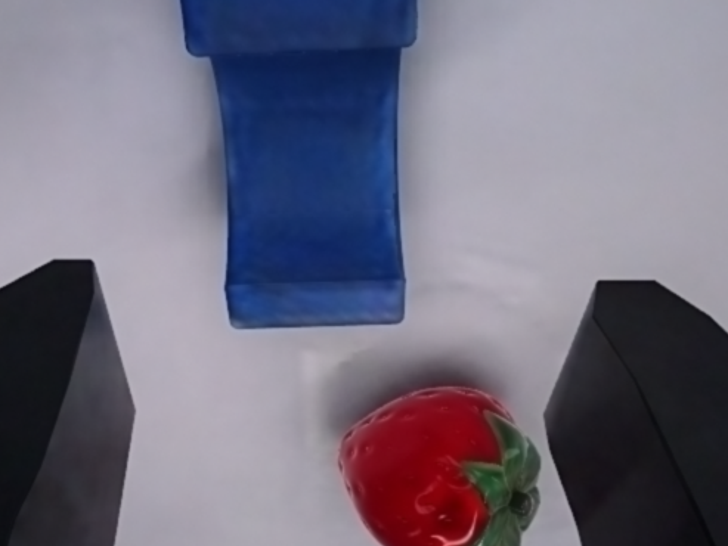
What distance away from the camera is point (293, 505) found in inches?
8.47

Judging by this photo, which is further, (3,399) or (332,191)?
(332,191)

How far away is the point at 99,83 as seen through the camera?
0.428ft

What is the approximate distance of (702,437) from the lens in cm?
6.7

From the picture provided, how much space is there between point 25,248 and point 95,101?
0.128 feet

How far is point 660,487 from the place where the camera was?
6.7 centimetres

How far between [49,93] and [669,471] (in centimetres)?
11.4

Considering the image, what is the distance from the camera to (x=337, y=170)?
0.131 m

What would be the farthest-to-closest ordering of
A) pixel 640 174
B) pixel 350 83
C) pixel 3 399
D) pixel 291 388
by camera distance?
pixel 291 388 → pixel 640 174 → pixel 350 83 → pixel 3 399

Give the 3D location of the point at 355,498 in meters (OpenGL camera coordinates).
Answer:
(-0.002, -0.050, -0.171)

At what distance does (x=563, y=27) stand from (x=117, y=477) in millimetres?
99

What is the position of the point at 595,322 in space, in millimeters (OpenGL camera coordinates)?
(24, -5, -81)

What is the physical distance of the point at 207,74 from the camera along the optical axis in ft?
0.429

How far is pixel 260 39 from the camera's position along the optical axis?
97 millimetres

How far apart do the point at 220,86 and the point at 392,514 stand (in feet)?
0.304

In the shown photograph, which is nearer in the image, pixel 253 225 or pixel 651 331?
pixel 651 331

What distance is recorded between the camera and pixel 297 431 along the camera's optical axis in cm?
19.4
